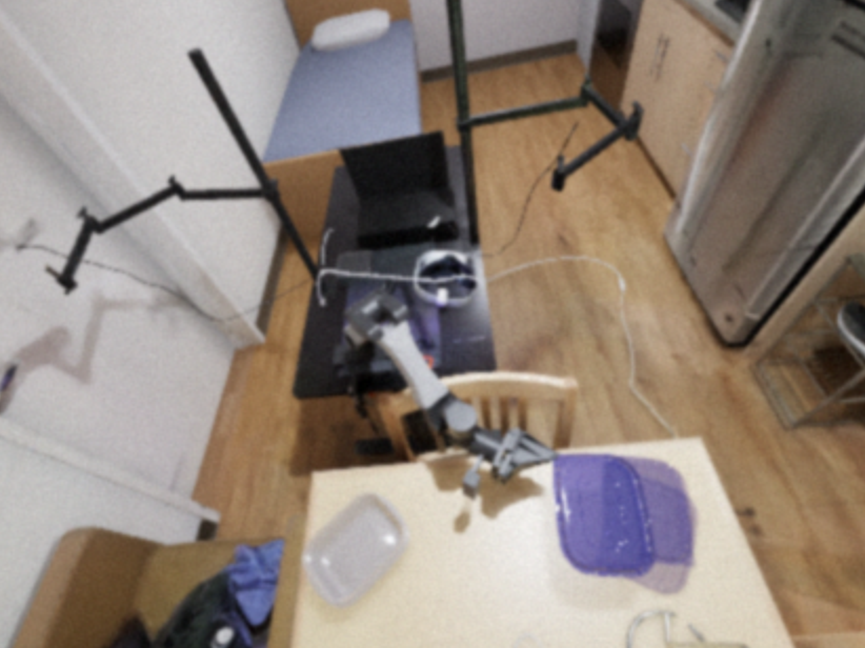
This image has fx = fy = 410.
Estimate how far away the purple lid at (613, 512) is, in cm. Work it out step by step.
True size ≈ 16.2 cm
Endpoints: (558, 521), (647, 508)
Size in pixels = √((647 - 558)² + (521 - 508)²) = 90 px
Distance = focal length · true size / size in pixels = 410 · 16.2 / 90 = 73.8 cm
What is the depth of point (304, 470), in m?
1.874
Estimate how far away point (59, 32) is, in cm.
131.5
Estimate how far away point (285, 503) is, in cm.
180.0
